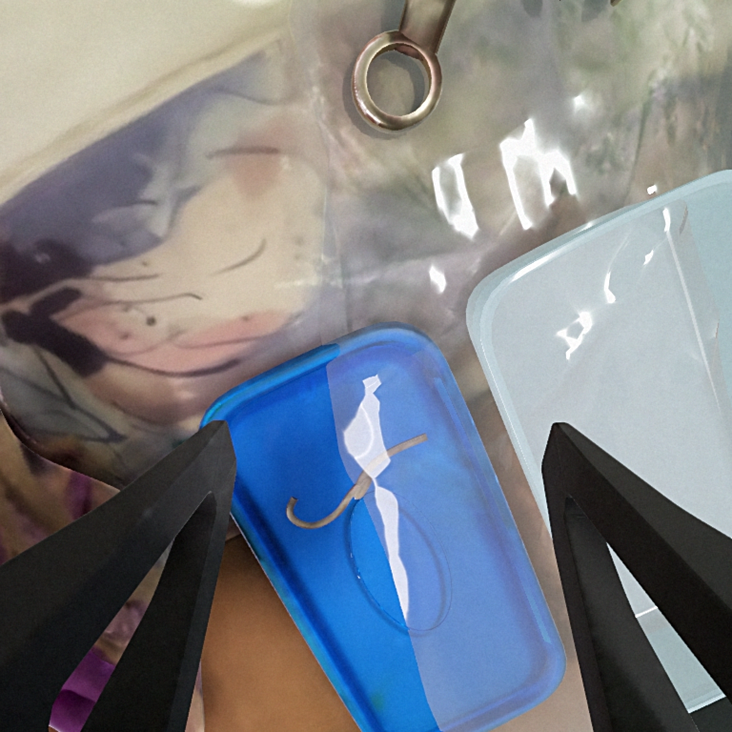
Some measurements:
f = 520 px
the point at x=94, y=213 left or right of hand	left
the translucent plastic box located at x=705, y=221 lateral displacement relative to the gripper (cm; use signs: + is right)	11
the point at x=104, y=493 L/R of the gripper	left
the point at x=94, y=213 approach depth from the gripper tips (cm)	9
